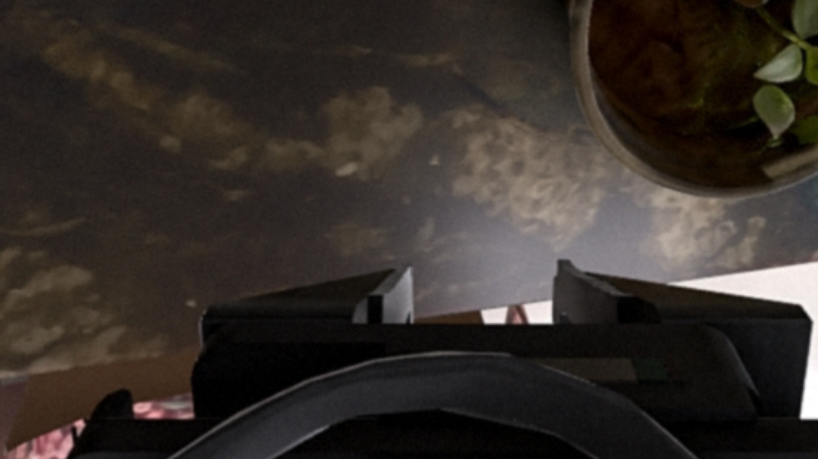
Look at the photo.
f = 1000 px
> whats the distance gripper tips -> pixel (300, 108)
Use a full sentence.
The straight-line distance between the gripper tips and pixel (300, 108) is 0.168 m.
